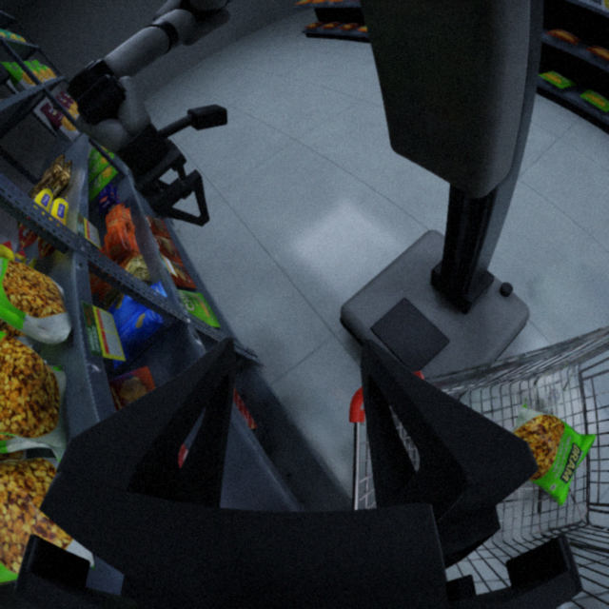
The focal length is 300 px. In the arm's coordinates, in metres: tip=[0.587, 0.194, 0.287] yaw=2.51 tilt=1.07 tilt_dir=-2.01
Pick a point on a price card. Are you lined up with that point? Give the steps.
Price card: at (106, 340)
Going straight down, the gripper lands at: (376, 413)
Error right in the picture ~ -0.352 m
Error up in the picture ~ 0.082 m
Picture right, in the arm's axes = (cos(yaw), sin(yaw)) = (cos(2.51), sin(2.51)) = (-0.807, 0.590)
Picture up, in the arm's axes = (-sin(yaw), cos(yaw)) = (-0.590, -0.807)
Move = error right * picture right + error up * picture up = -0.352 * (-0.807, 0.590) + 0.082 * (-0.590, -0.807) = (0.236, -0.274) m
Target = tip + move = (0.587, 0.194) + (0.236, -0.274) = (0.823, -0.080) m
Length of the move = sqrt(0.236**2 + (-0.274)**2) = 0.362 m
Lined up (within 0.02 m)? 0.362 >= 0.02, so no
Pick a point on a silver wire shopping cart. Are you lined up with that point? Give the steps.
Silver wire shopping cart: at (577, 341)
Going straight down, the gripper lands at: (376, 413)
Error right in the picture ~ 0.243 m
Error up in the picture ~ 0.028 m
Picture right, in the arm's axes = (cos(yaw), sin(yaw)) = (cos(2.51), sin(2.51)) = (-0.807, 0.590)
Picture up, in the arm's axes = (-sin(yaw), cos(yaw)) = (-0.590, -0.807)
Move = error right * picture right + error up * picture up = 0.243 * (-0.807, 0.590) + 0.028 * (-0.590, -0.807) = (-0.213, 0.121) m
Target = tip + move = (0.587, 0.194) + (-0.213, 0.121) = (0.374, 0.315) m
Length of the move = sqrt((-0.213)**2 + 0.121**2) = 0.245 m
Lined up (within 0.02 m)? 0.245 >= 0.02, so no
